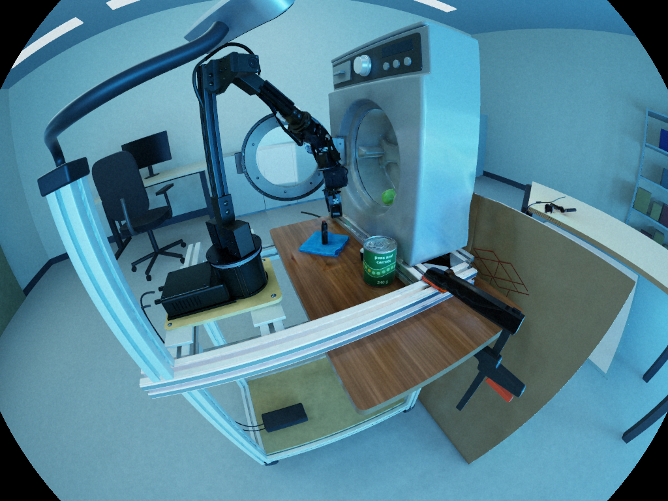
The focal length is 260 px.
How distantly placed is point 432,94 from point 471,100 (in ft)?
0.332

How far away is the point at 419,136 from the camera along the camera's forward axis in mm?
357

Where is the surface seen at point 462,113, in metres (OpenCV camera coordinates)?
(0.222, -0.237, 0.359)

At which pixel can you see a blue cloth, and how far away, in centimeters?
(339, 241), 65.6 centimeters

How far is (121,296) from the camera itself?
0.687 feet

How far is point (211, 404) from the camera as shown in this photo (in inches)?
16.66

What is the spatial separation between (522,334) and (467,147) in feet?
1.350

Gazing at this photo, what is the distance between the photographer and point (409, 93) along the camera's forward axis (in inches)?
13.49

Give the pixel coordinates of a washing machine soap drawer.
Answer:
(338, 74)

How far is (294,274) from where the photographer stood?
552 mm

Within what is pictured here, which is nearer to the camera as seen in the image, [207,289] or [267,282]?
[207,289]

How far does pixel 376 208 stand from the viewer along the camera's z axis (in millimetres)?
603

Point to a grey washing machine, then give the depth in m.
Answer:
(430, 76), 0.307 m

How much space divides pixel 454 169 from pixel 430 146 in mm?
78

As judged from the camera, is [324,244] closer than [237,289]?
No

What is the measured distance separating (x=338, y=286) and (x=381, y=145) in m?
0.405

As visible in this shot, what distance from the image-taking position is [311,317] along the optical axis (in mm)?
437

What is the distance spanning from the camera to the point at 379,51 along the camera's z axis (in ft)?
1.256

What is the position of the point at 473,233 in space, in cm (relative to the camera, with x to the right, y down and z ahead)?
(32.4, -3.9, 53.4)
